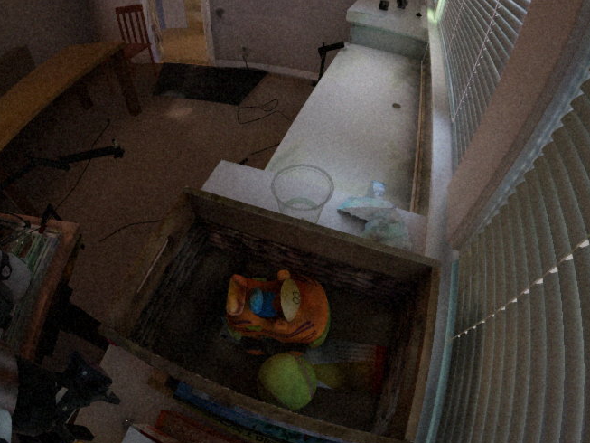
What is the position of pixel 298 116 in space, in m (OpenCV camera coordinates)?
(0.011, -0.382, 1.078)

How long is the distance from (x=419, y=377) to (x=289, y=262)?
213mm

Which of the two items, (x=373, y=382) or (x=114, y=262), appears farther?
(x=114, y=262)

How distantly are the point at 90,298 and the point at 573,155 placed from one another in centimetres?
205.1

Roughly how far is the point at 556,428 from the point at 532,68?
1.096ft

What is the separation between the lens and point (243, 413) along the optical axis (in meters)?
0.303

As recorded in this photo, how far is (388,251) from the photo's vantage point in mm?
303

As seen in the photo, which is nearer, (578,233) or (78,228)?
(578,233)

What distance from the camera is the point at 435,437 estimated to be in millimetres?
260

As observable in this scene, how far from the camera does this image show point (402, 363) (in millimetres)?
282

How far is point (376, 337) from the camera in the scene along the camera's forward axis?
0.355m

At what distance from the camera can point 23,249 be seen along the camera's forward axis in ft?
2.847

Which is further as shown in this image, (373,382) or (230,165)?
(230,165)

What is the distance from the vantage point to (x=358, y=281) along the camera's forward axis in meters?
0.367

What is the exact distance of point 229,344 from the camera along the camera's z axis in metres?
0.348

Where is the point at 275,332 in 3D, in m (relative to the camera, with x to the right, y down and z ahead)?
(-0.022, 0.118, 0.315)

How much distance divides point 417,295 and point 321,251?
119mm
